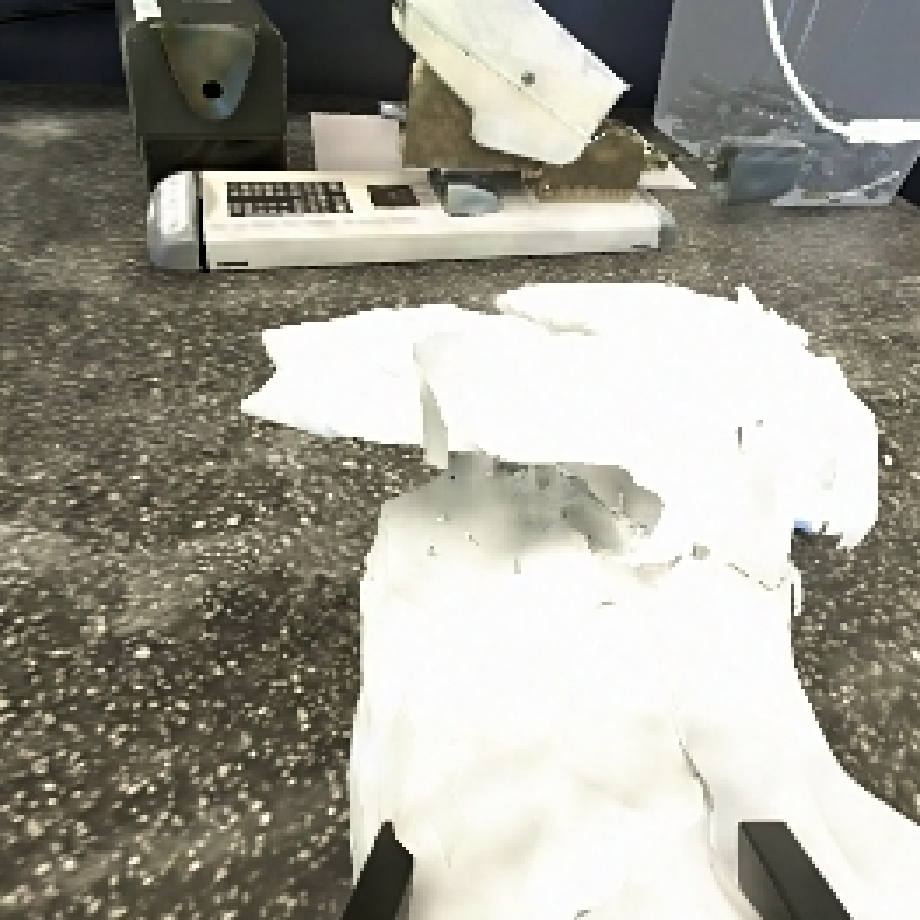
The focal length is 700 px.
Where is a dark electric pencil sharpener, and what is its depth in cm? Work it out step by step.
Pixel: (218, 68)
Edge pixels: (126, 83), (282, 62)
Size in pixels = sqrt((282 - 126)**2 + (83 - 62)**2) = 157 px
Actual size ~ 8.1 cm
Depth = focal length * actual size / size in pixels = 700 * 8.1 / 157 = 36.1 cm
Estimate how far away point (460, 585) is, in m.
0.138
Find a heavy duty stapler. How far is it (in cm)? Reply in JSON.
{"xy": [540, 96], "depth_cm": 39.0}
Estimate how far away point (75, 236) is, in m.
0.370
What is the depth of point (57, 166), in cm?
42.7
